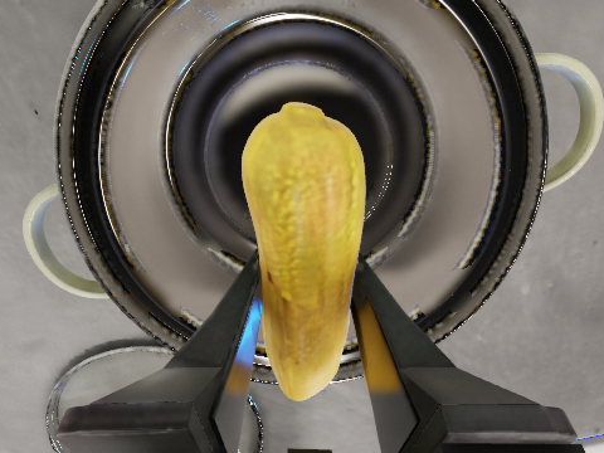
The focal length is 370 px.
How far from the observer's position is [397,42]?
22.4cm

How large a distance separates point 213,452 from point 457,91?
200mm

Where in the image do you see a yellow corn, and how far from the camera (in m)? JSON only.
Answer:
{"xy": [306, 156], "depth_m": 0.101}

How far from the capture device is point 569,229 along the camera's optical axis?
33.8 centimetres

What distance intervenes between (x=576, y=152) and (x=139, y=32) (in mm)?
222

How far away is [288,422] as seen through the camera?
0.412 meters

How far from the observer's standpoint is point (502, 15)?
15.5cm

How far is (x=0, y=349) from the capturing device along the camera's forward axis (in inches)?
14.45

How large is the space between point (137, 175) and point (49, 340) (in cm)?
25.9

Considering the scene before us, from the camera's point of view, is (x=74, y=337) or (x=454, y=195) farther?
(x=74, y=337)

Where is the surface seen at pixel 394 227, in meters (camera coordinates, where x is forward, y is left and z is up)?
(0.280, -0.070, 0.000)

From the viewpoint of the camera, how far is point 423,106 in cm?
24.8

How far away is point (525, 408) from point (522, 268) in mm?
319

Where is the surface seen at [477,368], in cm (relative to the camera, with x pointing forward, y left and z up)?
(39.1, -18.4, -14.9)

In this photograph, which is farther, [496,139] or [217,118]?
[217,118]

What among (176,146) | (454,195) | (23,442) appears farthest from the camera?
(23,442)

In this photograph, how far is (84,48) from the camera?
15.5cm

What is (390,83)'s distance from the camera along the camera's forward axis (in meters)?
0.244
